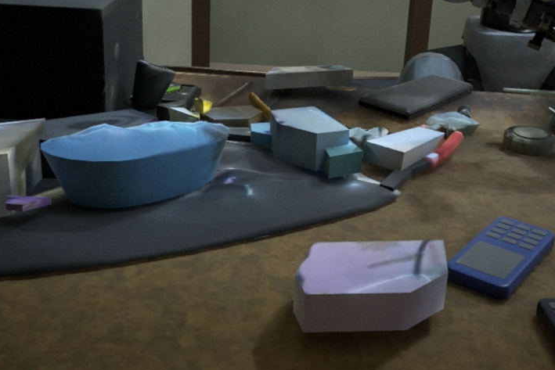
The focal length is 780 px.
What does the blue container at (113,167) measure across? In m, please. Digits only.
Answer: 0.068
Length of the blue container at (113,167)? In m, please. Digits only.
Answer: 0.149
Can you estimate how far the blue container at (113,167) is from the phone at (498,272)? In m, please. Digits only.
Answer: 0.309
